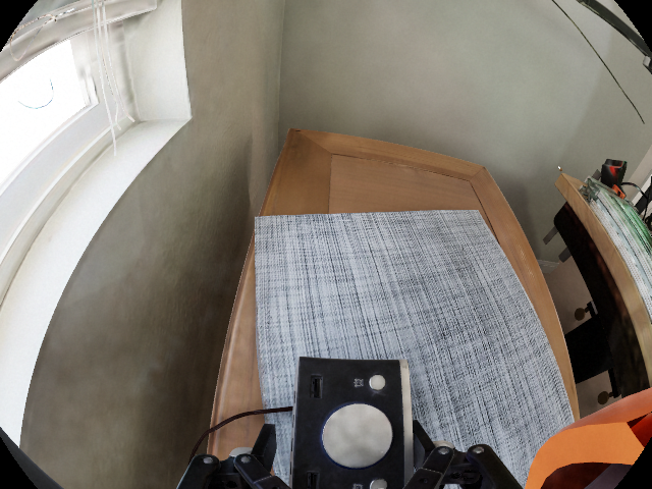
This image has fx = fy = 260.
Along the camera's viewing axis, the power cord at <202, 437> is 5.7 inches out.
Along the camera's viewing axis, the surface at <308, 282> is 9.8 inches out.
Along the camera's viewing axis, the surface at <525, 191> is 31.1 inches out.
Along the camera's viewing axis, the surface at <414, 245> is 11.8 inches out.
